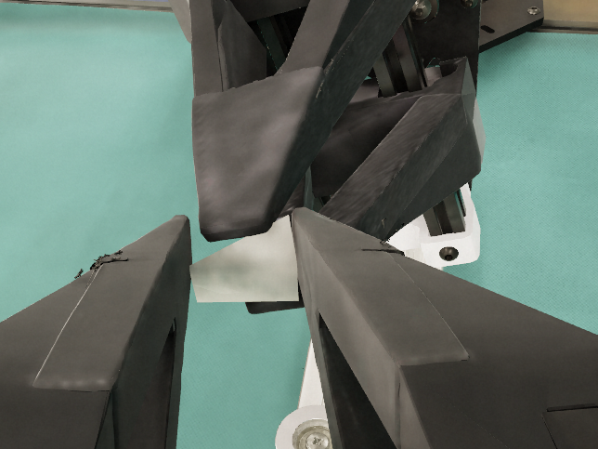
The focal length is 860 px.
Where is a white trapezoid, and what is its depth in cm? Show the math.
Position in the image: (239, 268)
Edge pixels: (195, 262), (296, 257)
Size in the image = sqrt((296 - 195)^2 + (262 - 257)^2) = 101 px
Actual size ≈ 1.8 cm
Depth = focal length * actual size / size in the image = 860 * 1.8 / 101 = 15.3 cm
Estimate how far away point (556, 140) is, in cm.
54.3
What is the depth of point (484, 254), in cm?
47.9
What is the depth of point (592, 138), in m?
0.542
